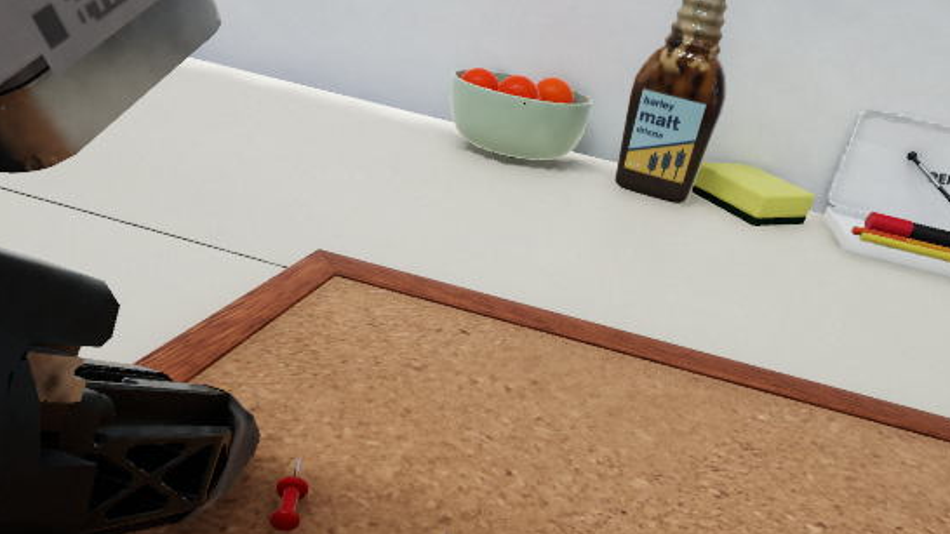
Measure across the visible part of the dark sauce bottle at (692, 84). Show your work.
Physical size ~ 7.2 cm
Opposite edges: (640, 69), (727, 94)
Apparent size = sqrt((727 - 640)**2 + (94 - 69)**2) = 91 px
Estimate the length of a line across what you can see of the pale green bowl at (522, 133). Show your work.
Physical size ~ 11.9 cm
Opposite edges: (450, 106), (584, 131)
Apparent size = sqrt((584 - 450)**2 + (131 - 106)**2) = 136 px
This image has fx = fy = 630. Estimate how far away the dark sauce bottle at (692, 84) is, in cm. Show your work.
Depth = focal length * physical size / apparent size = 630 * 7.2 / 91 = 49.8 cm
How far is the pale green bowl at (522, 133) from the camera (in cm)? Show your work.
Depth = focal length * physical size / apparent size = 630 * 11.9 / 136 = 55.1 cm
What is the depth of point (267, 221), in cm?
35.3
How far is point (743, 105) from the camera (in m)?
0.59
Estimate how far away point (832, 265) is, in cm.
48.2
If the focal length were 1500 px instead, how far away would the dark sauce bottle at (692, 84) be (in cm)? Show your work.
Depth = focal length * physical size / apparent size = 1500 * 7.2 / 91 = 118.7 cm
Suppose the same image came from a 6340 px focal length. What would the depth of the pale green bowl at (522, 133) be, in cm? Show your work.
Depth = focal length * physical size / apparent size = 6340 * 11.9 / 136 = 554.8 cm
